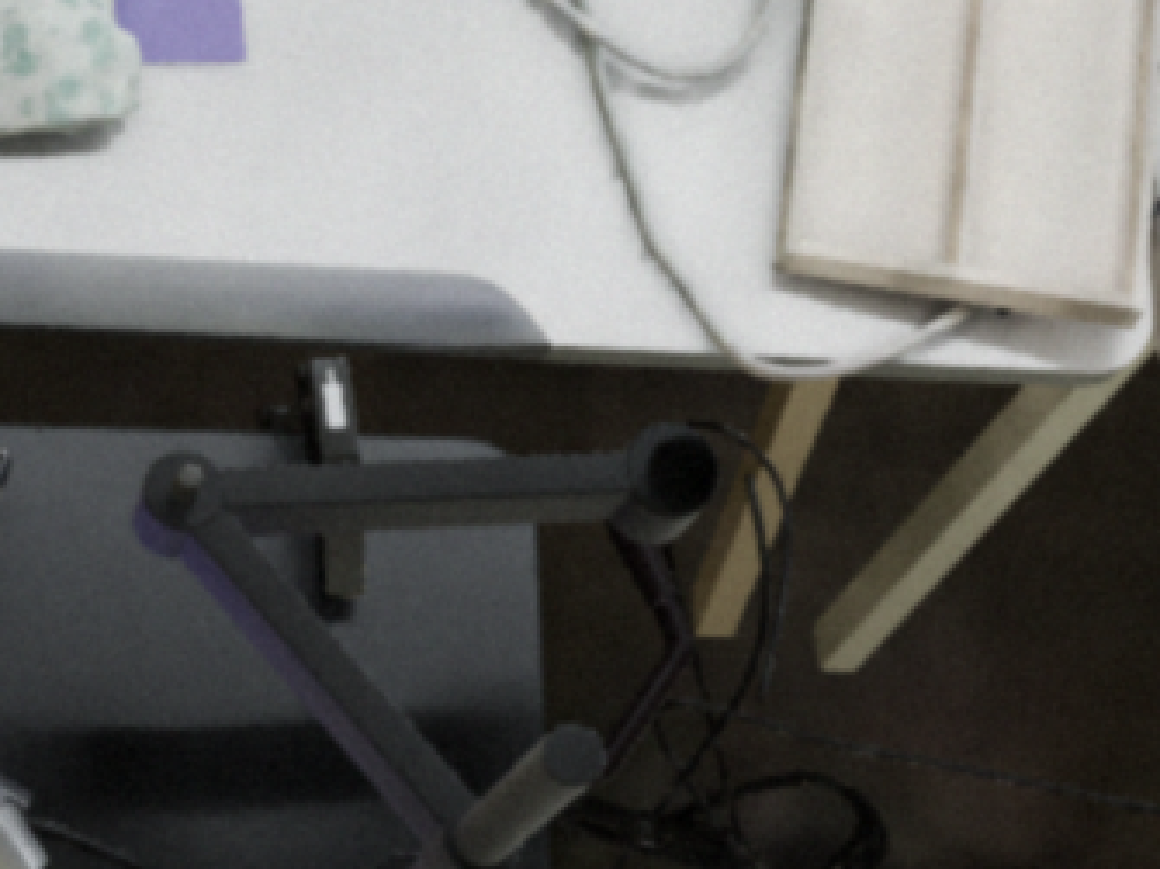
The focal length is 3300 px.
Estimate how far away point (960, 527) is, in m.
2.15
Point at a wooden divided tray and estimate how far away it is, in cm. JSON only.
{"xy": [998, 188], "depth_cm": 168.7}
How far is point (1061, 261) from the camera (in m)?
1.67
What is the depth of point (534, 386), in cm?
239.3
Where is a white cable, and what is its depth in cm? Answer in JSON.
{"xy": [604, 102], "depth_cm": 167.7}
